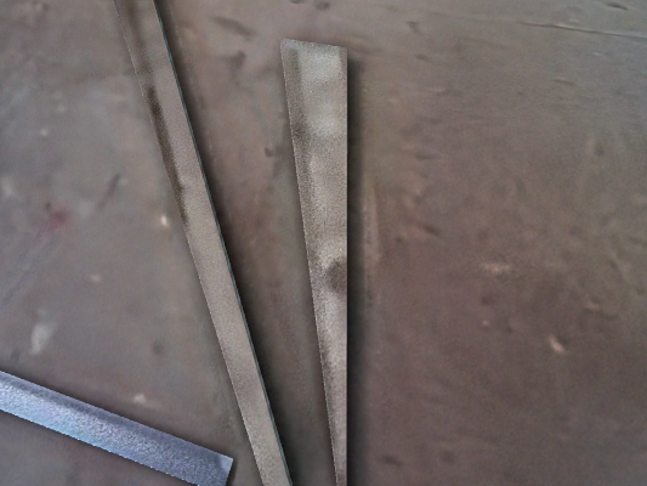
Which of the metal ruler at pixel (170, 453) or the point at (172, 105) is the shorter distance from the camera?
the metal ruler at pixel (170, 453)

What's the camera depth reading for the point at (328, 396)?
about 49.4 cm

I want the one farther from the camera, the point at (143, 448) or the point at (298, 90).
the point at (298, 90)

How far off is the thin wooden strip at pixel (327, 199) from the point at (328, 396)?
about 17.8 cm

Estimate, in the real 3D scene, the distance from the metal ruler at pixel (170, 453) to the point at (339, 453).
about 14.5 cm

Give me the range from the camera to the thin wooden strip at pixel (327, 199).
about 54.7 cm

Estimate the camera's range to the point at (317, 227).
about 53.9 cm

